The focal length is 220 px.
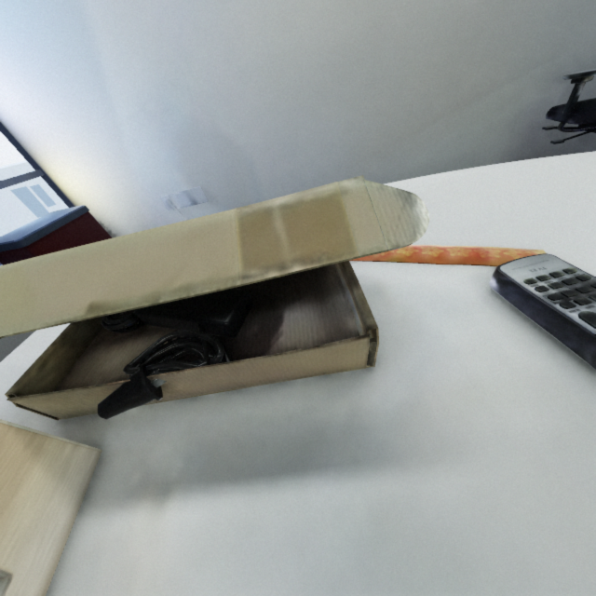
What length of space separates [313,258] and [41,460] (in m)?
0.185

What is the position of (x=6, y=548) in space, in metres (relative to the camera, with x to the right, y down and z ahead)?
(-0.134, 0.115, 0.099)

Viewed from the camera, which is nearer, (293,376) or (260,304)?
(293,376)

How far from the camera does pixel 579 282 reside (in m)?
0.155

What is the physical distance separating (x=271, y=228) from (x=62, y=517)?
198 mm

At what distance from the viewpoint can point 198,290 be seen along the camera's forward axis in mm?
92

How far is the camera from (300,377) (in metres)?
0.162

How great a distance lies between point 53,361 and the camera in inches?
6.87

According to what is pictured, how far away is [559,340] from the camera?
14.6 centimetres

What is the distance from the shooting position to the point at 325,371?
15.7cm

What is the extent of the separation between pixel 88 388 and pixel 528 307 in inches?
12.32

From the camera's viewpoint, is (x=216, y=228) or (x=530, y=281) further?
(x=530, y=281)

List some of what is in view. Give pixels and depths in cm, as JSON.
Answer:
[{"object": "remote", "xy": [554, 283], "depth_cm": 15.8}, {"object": "cardboard box", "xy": [107, 279], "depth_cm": 10.0}]

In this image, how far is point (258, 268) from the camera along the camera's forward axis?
0.299ft

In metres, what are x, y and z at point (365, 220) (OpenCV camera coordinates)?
(0.029, -0.033, 0.092)

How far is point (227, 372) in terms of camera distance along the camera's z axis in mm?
144

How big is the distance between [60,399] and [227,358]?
0.120 m

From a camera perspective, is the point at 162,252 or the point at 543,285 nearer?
the point at 162,252
